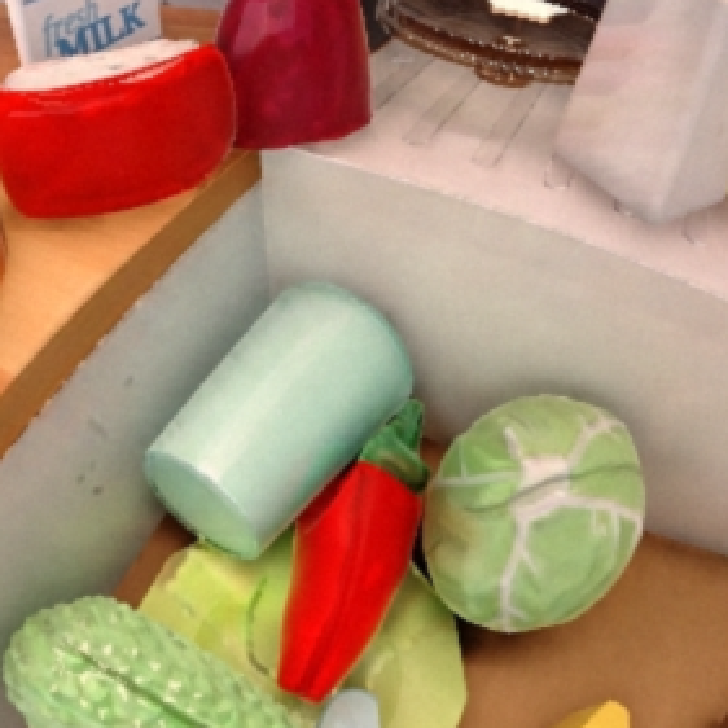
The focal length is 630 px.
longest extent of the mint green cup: 3.0 inches
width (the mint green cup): 1.6 inches
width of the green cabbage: 2.2 inches
